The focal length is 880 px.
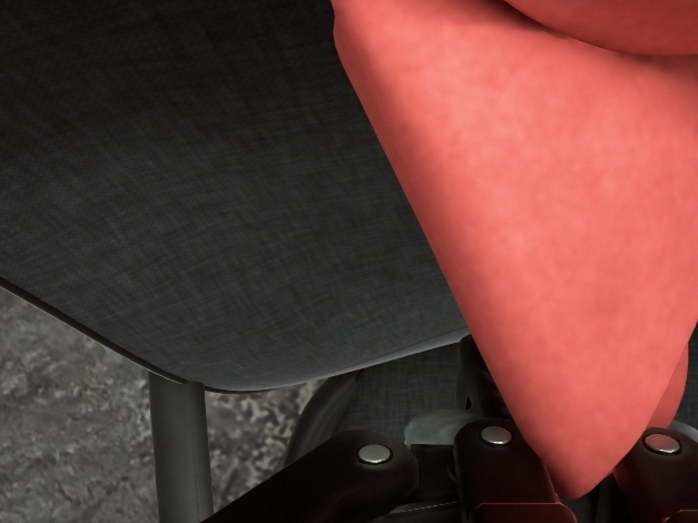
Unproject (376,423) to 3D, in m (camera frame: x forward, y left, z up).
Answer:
(0.613, -0.019, -0.113)

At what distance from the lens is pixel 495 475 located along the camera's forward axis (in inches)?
4.49

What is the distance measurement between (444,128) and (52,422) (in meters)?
1.171

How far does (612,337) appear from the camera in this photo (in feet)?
0.360

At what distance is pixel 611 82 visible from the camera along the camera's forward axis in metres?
0.109

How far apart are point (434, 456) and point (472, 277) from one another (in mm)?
33

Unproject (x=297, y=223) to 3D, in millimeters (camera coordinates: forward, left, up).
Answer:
(304, 18, 13)

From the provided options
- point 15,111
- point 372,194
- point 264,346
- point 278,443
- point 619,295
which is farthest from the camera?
point 278,443

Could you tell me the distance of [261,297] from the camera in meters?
0.346

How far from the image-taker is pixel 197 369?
0.395 meters

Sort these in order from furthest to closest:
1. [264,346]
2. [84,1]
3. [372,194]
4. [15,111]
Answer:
[264,346]
[372,194]
[15,111]
[84,1]

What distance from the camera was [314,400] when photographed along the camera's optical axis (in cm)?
61.8

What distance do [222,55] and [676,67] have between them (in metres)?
0.121

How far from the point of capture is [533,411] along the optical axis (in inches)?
4.48

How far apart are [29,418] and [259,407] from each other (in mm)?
328

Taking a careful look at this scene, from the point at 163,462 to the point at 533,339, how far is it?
33.4 centimetres

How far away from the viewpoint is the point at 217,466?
3.709 feet

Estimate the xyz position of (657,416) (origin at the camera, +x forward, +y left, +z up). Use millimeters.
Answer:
(128, -44, -22)

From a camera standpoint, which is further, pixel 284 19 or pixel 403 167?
pixel 284 19

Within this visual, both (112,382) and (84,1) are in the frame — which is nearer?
(84,1)

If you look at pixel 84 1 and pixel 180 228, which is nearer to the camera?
pixel 84 1

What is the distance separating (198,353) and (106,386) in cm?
83.3

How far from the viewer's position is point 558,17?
0.341 ft
